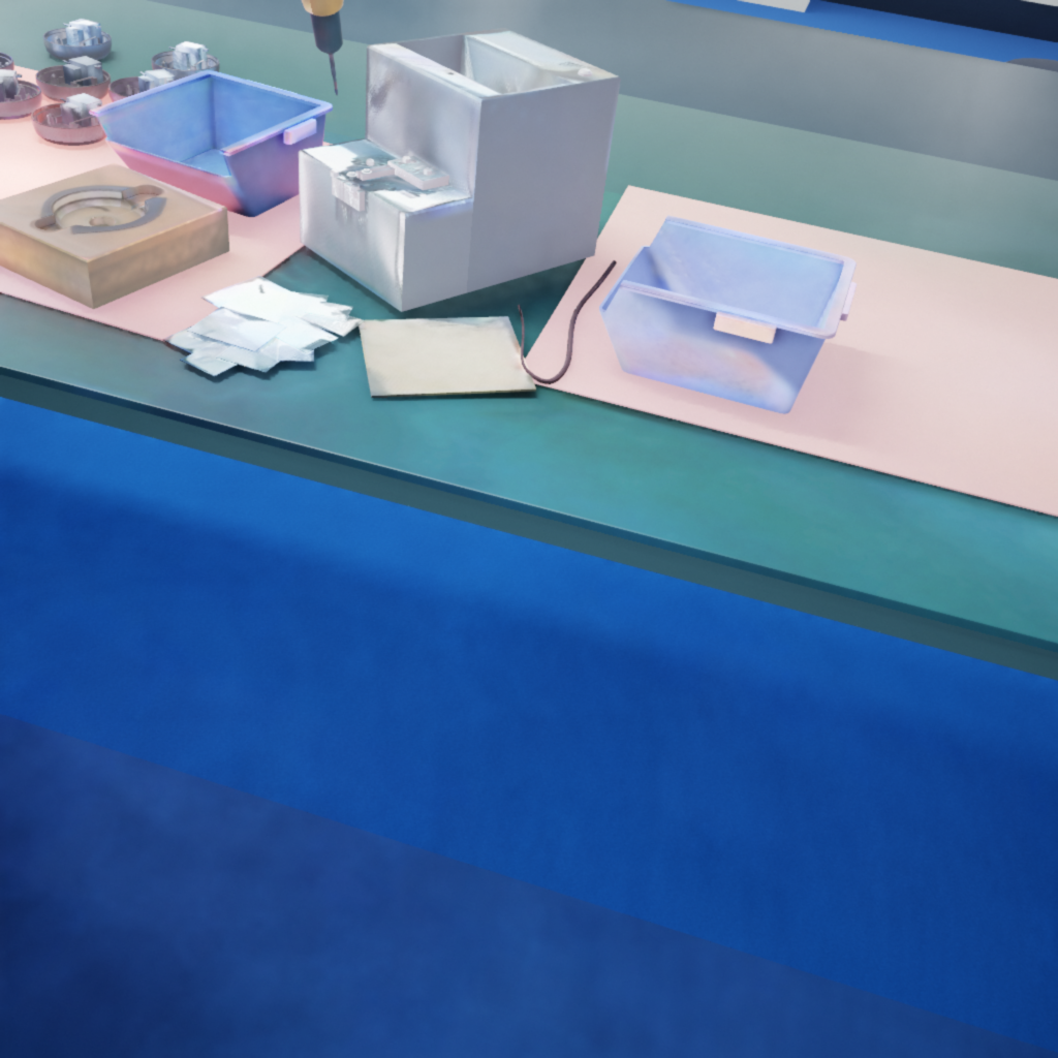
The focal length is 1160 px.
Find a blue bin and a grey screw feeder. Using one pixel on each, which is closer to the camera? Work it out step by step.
Blue bin: pixel (727, 316), depth ~ 70.5 cm
Grey screw feeder: pixel (461, 186), depth ~ 78.4 cm
Depths: 70.5 < 78.4
Answer: blue bin
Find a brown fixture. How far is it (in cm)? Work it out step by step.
Position in the image: (60, 249)
Edge pixels: (5, 267), (211, 201)
Span in the image = sqrt((211 - 5)**2 + (267 - 201)**2) = 216 px
Real span ~ 14.6 cm
Distance = focal length * real span / span in the image = 1160 * 14.6 / 216 = 78.4 cm
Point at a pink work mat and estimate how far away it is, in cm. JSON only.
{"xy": [133, 314], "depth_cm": 75.7}
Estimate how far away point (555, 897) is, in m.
1.38
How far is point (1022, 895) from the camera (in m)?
1.45
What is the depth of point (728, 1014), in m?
1.28
